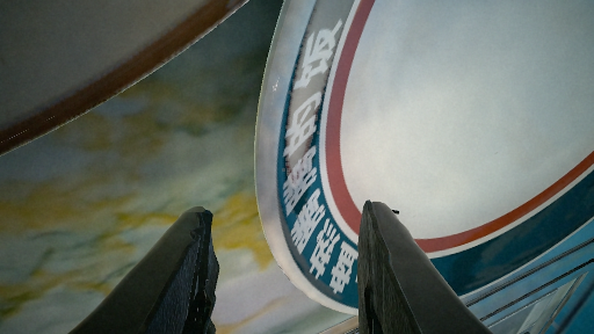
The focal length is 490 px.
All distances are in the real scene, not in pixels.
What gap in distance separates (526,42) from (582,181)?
84mm

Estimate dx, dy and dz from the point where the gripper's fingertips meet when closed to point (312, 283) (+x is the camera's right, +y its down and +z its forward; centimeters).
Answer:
(0.6, 1.5, 2.6)

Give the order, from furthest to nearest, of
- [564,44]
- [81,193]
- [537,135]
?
[537,135] > [564,44] > [81,193]

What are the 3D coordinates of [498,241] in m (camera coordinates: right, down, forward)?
(0.073, 0.027, 0.176)

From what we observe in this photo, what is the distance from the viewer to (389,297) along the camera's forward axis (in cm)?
6.2

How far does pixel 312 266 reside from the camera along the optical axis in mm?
115

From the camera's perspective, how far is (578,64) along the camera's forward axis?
0.140m

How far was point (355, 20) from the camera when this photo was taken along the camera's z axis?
3.42 inches

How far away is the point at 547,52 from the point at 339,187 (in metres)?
0.068

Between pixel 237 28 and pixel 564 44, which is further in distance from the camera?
pixel 564 44

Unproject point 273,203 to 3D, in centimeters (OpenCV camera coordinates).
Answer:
(-0.4, 0.7, 9.1)

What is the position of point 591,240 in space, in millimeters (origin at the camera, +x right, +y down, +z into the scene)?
(164, 41, 271)

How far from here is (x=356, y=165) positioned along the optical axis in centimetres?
11.7

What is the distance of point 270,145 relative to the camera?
8.1 cm

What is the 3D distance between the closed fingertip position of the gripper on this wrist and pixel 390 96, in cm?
4.2

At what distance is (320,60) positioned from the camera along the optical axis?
3.29 inches

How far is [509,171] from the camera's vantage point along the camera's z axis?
0.161 meters

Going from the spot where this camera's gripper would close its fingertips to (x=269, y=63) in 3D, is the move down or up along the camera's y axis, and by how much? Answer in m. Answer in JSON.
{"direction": "up", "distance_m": 0.029}

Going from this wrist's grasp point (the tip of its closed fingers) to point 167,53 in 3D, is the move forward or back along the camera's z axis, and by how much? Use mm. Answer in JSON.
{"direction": "back", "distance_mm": 45}

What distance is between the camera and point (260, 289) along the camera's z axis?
0.477ft

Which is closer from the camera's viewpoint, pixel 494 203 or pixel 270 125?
pixel 270 125

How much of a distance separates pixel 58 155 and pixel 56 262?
0.092 ft

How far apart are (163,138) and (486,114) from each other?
0.088 m

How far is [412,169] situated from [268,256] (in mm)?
47

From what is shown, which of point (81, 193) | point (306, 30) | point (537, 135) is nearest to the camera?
point (306, 30)

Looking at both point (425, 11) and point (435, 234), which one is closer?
point (425, 11)

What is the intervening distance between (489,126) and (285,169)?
0.249 feet
